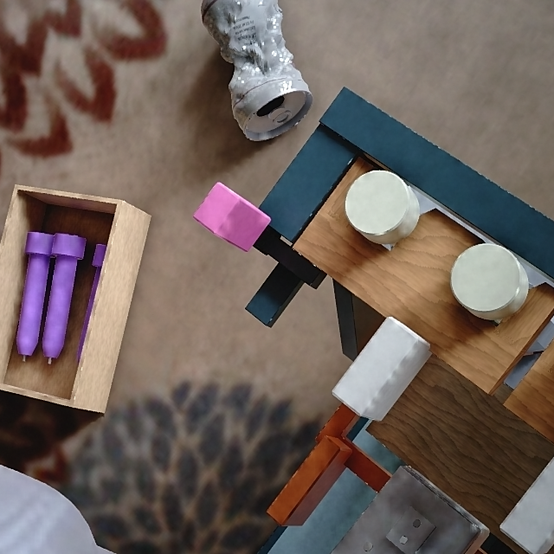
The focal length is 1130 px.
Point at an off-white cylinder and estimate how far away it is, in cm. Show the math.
Pixel: (482, 280)
Opposite edges: (461, 253), (517, 309)
Size in pixels = √((517 − 461)² + (309 − 253)²) = 79 px
Actual size ≈ 2.7 cm
Distance = focal length × actual size / size in pixels = 1130 × 2.7 / 79 = 38.6 cm
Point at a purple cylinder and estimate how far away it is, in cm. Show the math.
Pixel: (39, 253)
Opposite edges: (31, 355), (42, 233)
Size in pixels = √((42 − 31)² + (355 − 233)²) = 122 px
Actual size ≈ 9.2 cm
Distance = focal length × actual size / size in pixels = 1130 × 9.2 / 122 = 85.2 cm
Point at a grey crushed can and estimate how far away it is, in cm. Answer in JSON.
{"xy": [267, 80], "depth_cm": 76.6}
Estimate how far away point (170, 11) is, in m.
0.868
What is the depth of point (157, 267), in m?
0.829
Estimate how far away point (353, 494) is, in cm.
72.7
